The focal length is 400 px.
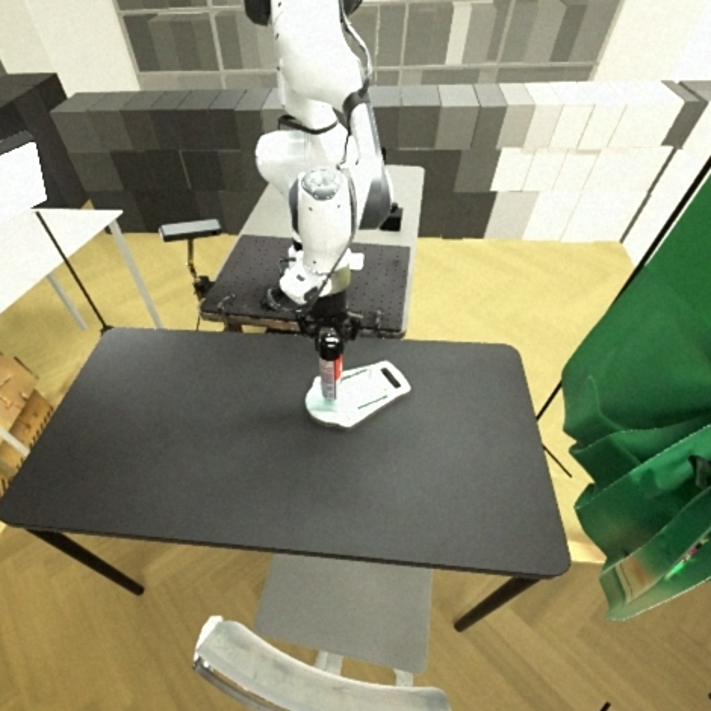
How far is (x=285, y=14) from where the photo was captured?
0.74 m

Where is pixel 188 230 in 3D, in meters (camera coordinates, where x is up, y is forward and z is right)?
(0.339, 1.165, -0.467)

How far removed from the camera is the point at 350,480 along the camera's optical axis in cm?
89.8

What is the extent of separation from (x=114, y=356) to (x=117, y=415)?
0.806 ft

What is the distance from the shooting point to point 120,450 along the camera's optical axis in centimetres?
93.4

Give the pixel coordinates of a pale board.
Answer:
(362, 394)

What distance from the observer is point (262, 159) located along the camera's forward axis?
1.10 metres

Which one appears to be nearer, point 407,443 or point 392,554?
point 392,554

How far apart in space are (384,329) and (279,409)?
1.404ft

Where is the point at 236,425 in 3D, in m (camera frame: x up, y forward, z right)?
(-0.182, 1.003, -0.310)

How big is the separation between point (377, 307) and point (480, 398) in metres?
0.45

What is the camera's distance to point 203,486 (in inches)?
34.22

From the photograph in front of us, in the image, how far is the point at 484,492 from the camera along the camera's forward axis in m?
0.89

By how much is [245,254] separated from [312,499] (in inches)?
40.46

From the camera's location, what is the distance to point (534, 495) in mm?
889

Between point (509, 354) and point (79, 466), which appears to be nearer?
point (79, 466)

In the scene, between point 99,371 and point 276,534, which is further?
point 99,371

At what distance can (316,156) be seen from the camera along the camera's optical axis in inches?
43.23
